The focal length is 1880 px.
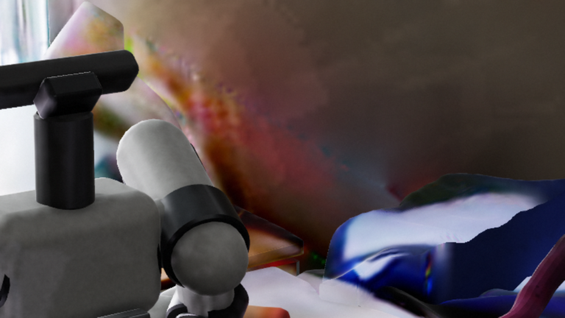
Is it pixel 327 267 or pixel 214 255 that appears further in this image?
pixel 327 267

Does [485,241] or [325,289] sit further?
[485,241]

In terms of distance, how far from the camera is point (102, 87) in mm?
1901

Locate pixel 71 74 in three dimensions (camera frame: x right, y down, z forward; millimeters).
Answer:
(-209, -83, 1856)

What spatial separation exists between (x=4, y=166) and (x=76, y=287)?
133.3 cm

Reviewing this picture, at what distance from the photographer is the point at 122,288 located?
1913 mm

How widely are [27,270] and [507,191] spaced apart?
74.80 inches

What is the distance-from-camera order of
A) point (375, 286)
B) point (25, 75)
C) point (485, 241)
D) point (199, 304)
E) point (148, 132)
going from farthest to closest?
point (485, 241), point (375, 286), point (199, 304), point (148, 132), point (25, 75)

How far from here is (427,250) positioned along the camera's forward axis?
3221 mm

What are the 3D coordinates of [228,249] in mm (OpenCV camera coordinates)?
(-55, 93, 1914)

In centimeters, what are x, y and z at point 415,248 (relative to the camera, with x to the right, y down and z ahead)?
(22.8, 15.3, 321.5)

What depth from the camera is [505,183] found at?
3.67 metres

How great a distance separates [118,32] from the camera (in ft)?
10.73

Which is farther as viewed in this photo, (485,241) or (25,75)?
(485,241)

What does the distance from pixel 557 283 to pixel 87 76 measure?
1199mm

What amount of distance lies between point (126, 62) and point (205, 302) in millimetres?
402

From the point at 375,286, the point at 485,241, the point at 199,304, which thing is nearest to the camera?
the point at 199,304

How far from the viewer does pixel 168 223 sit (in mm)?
1942

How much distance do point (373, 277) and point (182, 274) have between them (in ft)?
4.18

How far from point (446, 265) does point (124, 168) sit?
4.405ft

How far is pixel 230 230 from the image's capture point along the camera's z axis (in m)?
1.93

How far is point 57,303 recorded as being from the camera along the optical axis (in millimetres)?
1871

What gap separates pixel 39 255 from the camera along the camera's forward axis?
184.7cm
